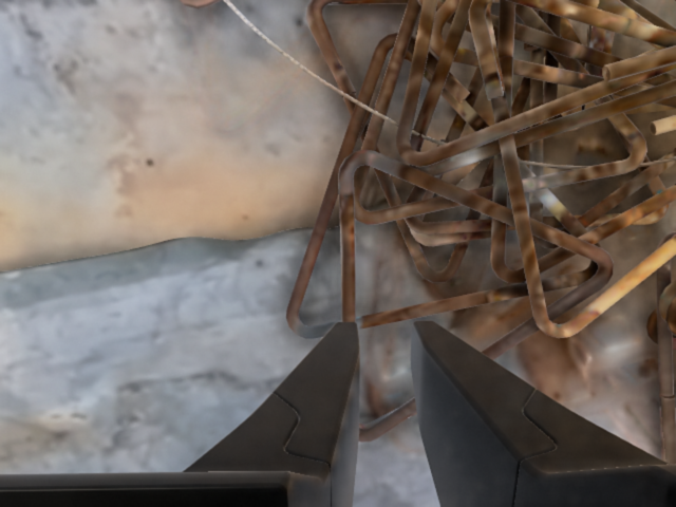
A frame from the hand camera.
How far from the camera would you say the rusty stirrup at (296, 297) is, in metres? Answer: About 0.226 m
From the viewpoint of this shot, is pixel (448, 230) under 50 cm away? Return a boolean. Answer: True
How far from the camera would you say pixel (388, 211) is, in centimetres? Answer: About 20.6 cm
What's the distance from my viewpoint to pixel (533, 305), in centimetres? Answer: About 20.4 cm
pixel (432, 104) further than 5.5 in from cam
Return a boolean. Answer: True
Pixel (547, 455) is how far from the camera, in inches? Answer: About 2.4 in
